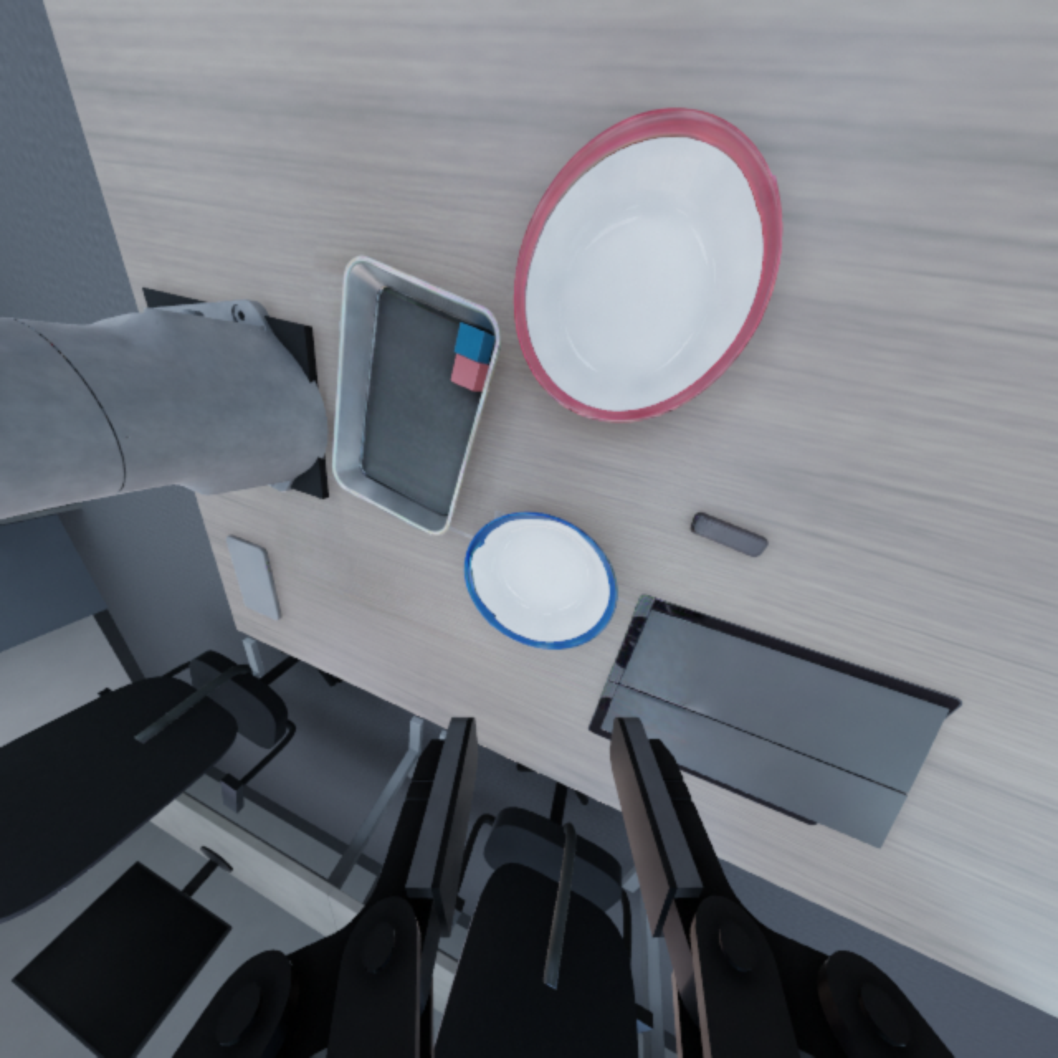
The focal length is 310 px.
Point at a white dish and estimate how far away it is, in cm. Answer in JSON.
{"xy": [536, 556], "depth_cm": 30.3}
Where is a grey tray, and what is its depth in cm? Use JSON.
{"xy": [364, 276], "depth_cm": 23.4}
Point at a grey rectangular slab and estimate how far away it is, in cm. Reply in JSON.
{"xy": [257, 589], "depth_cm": 46.7}
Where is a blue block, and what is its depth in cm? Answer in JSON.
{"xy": [468, 339], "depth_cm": 22.5}
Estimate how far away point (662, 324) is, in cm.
20.5
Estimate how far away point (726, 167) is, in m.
0.154
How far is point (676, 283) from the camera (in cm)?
19.4
